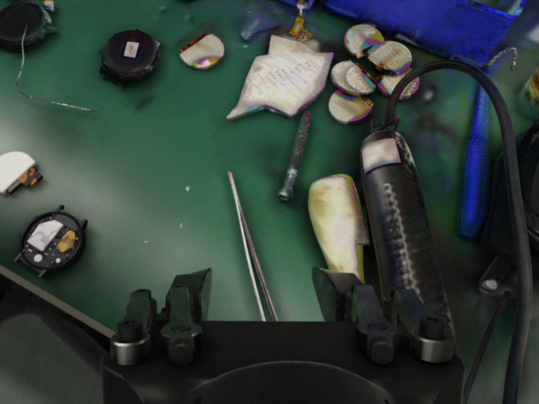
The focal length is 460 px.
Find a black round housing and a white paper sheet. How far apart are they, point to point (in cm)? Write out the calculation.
Black round housing: pixel (134, 64), depth ≈ 35.5 cm
White paper sheet: pixel (300, 75), depth ≈ 35.8 cm
Difference across the image ≈ 12.9 cm
Depth difference = 35.8 − 35.5 = 0.3 cm
Total distance = √(difference across the image² + depth difference²) = √(12.9² + 0.3²) = 12.9 cm
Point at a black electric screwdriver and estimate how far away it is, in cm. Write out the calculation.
Location: (391, 186)
Edge pixels: (374, 247), (431, 234)
Apparent size = √((431 − 374)² + (247 − 234)²) = 58 px
Actual size ≈ 3.4 cm
Distance from the camera = focal length × actual size / apparent size = 460 × 3.4 / 58 = 27.0 cm
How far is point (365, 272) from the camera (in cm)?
29.9
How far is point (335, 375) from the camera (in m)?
0.09
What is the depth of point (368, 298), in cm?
14.3
